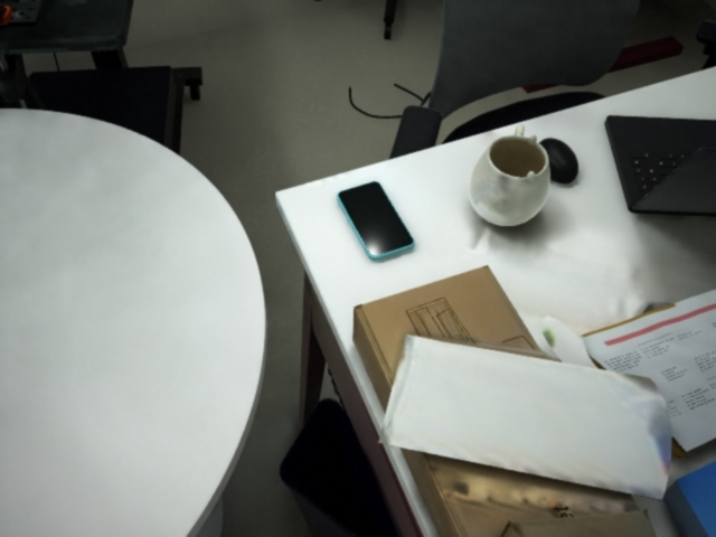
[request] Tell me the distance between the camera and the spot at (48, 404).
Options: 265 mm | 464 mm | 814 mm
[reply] 814 mm
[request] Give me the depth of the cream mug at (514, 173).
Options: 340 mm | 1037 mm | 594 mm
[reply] 1037 mm
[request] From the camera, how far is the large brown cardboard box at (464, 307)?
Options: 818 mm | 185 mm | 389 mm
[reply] 818 mm
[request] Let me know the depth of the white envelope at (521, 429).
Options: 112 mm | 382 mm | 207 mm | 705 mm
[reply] 705 mm
